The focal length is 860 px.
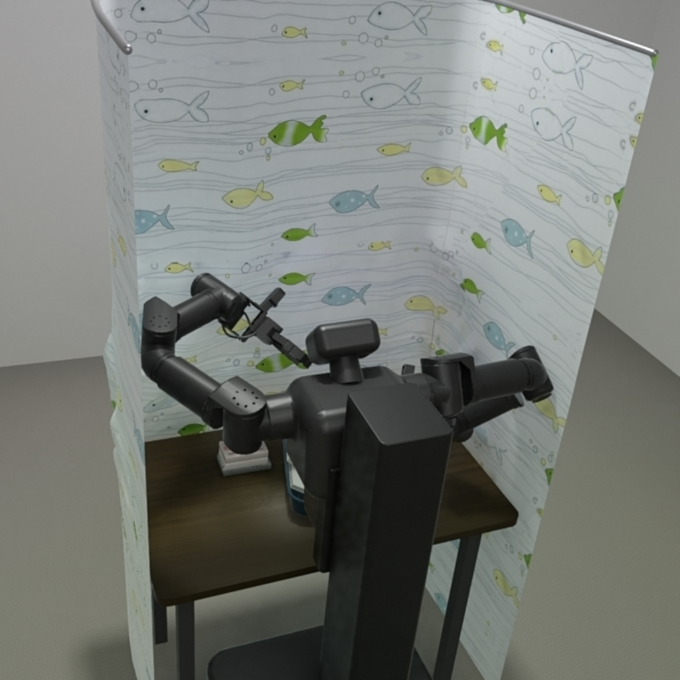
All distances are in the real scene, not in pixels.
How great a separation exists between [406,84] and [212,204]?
1.932 ft

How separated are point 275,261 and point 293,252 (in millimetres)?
54

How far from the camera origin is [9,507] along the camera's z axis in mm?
3257

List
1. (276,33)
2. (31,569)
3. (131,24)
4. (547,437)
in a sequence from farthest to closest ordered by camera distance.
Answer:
1. (31,569)
2. (547,437)
3. (276,33)
4. (131,24)

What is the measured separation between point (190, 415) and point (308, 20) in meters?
1.126

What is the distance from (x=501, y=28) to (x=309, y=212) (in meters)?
0.660

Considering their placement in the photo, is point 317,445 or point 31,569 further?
point 31,569

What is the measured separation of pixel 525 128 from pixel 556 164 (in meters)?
0.148

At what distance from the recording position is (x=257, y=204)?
2.182m

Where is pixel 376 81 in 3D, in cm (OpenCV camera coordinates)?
(9.3, -65.3, 218.0)

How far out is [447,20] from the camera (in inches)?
85.48

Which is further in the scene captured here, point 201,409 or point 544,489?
point 544,489

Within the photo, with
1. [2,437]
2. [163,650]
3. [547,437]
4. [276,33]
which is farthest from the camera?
[2,437]

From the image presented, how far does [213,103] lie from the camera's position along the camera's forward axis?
2.010 metres

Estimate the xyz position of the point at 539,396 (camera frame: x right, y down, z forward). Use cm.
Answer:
(49.1, 14.0, 212.5)

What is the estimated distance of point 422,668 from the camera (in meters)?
2.369

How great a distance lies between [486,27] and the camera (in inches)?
85.07

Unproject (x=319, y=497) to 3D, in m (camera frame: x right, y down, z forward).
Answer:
(-0.044, 0.331, 1.813)

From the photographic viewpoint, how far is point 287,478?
2.273m

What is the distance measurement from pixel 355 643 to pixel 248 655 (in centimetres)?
65.5

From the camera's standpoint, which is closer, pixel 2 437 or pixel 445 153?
pixel 445 153

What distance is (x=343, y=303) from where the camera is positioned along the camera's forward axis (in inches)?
97.70

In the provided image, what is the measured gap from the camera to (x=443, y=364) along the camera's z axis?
1934mm
